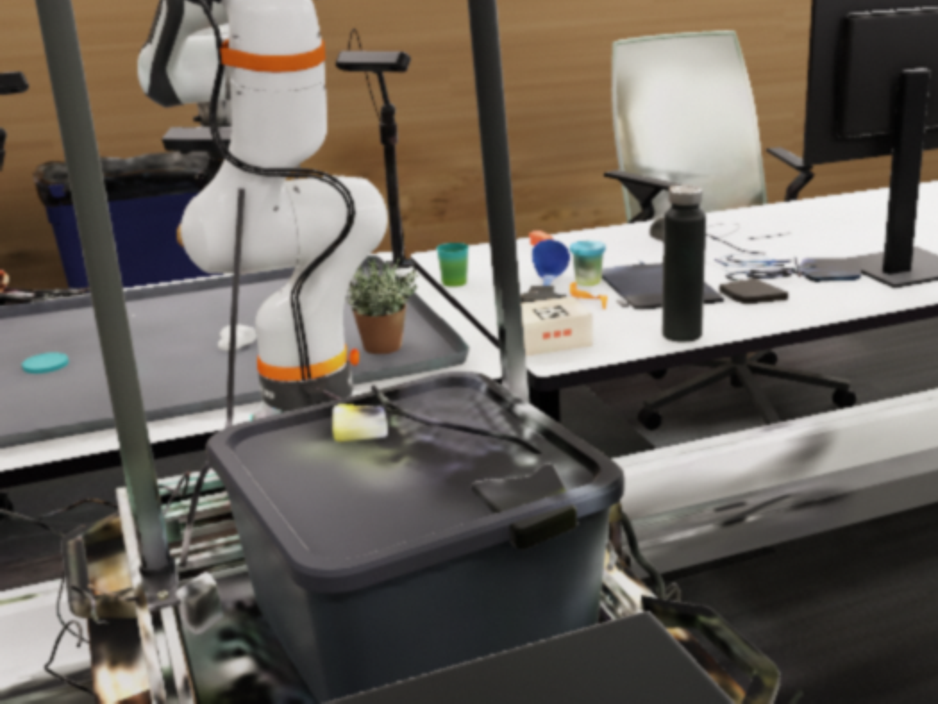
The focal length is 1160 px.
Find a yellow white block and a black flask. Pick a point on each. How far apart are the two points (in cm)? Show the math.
Yellow white block: at (358, 417), depth ≈ 131.6 cm
Black flask: at (676, 301), depth ≈ 200.4 cm
Offset in the image plane ≈ 45.2 cm
Depth offset = 200.4 - 131.6 = 68.8 cm
Total distance = sqrt(offset in the image plane^2 + depth offset^2) = sqrt(45.2^2 + 68.8^2) = 82.3 cm
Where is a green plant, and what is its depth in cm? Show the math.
Pixel: (385, 297)
Edge pixels: (365, 350), (388, 264)
Apparent span = sqrt((388 - 365)^2 + (350 - 264)^2) = 89 px
Physical span ≈ 15.7 cm
Distance from the camera = focal length * physical span / apparent span = 1160 * 15.7 / 89 = 204.6 cm
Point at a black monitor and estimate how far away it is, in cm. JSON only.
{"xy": [862, 40], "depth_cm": 214.7}
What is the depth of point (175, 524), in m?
1.501
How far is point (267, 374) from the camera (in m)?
1.495
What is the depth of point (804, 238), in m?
2.608
